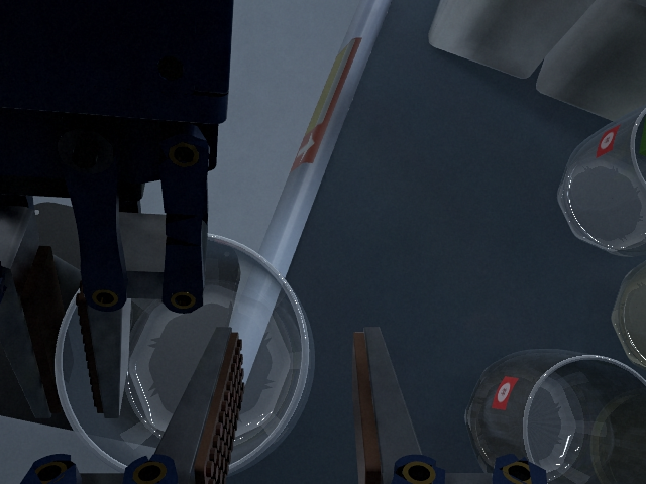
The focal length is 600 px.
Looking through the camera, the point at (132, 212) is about 16.3 cm away.
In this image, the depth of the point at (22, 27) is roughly 9.6 cm.
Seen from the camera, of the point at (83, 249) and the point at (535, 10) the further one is the point at (535, 10).
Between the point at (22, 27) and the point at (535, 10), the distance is 33.4 cm.
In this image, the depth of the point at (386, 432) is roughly 12.8 cm.
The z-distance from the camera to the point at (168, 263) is 14.0 cm.
